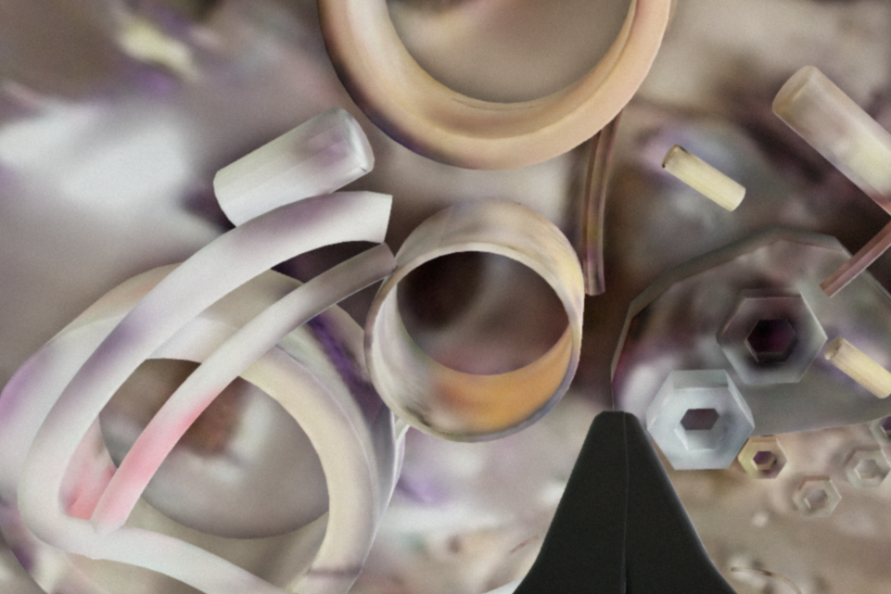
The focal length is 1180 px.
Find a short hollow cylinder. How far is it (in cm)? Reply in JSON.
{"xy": [388, 358], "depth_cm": 16.8}
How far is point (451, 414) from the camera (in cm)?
17.0
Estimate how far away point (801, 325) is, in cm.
16.9
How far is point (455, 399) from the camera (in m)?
0.174
